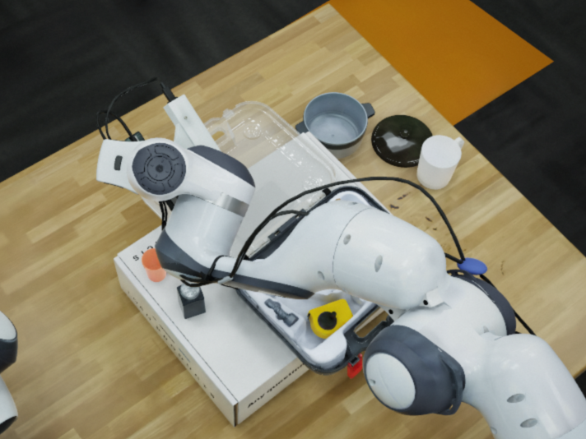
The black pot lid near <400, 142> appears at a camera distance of 1.78 meters.
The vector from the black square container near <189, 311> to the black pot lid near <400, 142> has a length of 0.58 meters.
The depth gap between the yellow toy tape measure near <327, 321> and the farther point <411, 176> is 0.33 meters.
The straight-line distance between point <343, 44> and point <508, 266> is 0.59 meters.
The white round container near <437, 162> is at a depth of 1.68 meters.
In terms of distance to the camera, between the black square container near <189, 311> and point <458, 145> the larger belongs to point <458, 145>.
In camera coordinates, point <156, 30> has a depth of 2.86 meters.
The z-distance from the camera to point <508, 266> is 1.67 meters.
